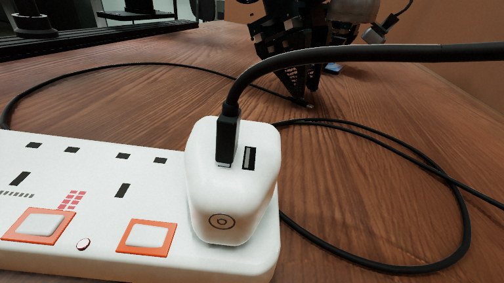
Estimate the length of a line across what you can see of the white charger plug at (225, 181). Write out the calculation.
Physical span ≈ 3.8 cm
Edge pixels: (185, 176), (274, 187)
Span in pixels = √((274 - 185)² + (187 - 176)²) = 90 px
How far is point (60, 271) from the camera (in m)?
0.093
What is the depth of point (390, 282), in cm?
11.3
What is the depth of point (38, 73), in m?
0.275
